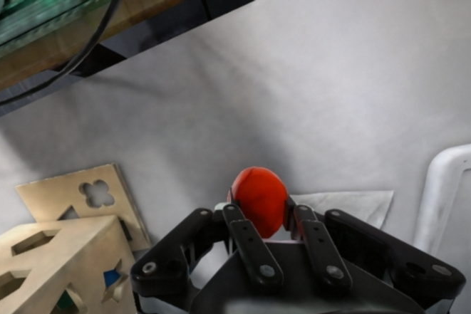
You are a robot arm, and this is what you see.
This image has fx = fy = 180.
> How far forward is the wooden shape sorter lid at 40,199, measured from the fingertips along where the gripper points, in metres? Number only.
0.053
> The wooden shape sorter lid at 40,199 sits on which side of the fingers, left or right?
left
